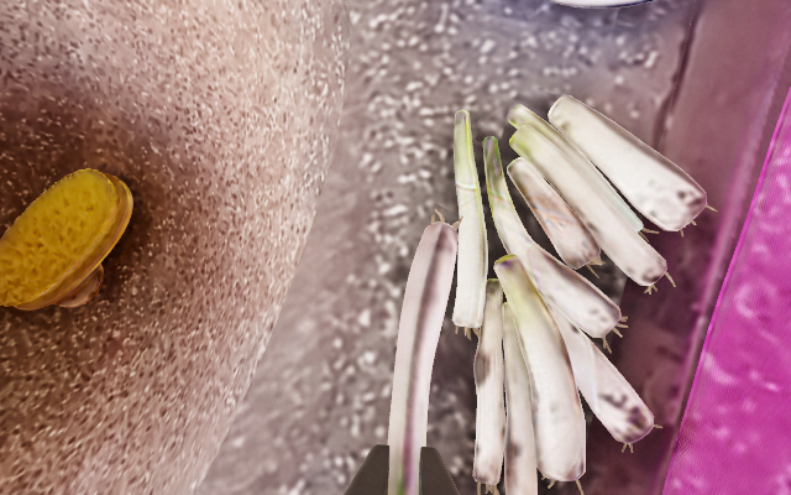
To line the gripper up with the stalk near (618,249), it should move 6.3cm right and 1.8cm up.
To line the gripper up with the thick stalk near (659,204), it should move 7.5cm right and 3.1cm up.
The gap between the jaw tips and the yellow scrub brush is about 38.9cm.
